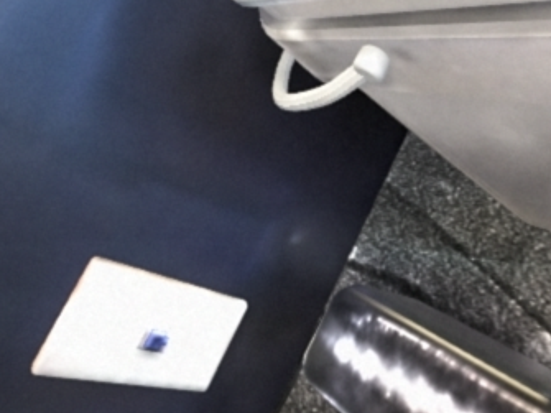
For the surface at (193,211) versus the surface at (334,97), closer to the camera is the surface at (334,97).
The scene depth at the surface at (392,326) is 22.1 cm.
The actual distance between the surface at (0,311) and the surface at (173,12) is close to 18.9 cm.
The vector from the surface at (392,326) to the surface at (193,211) has a length of 16.0 cm.
